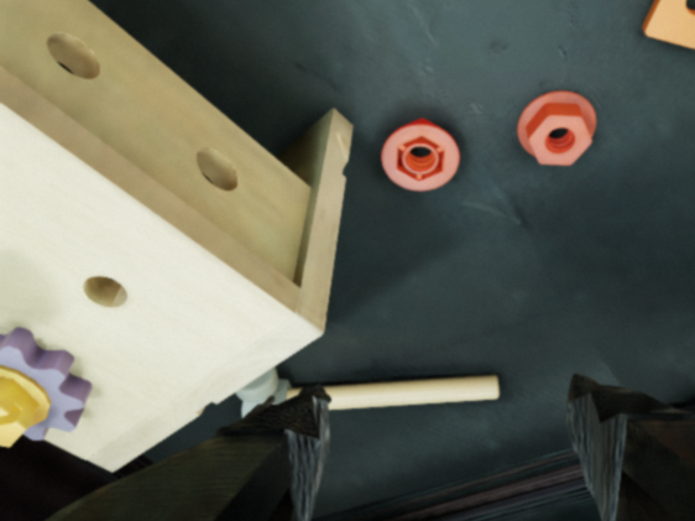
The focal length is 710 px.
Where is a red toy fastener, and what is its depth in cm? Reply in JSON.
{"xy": [550, 105], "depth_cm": 30.2}
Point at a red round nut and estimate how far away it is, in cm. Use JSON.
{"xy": [437, 162], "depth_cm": 31.5}
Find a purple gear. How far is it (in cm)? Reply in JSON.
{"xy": [58, 385], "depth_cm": 23.5}
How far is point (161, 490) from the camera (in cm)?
8.9
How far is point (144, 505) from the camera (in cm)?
8.5
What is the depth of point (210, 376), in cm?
24.3
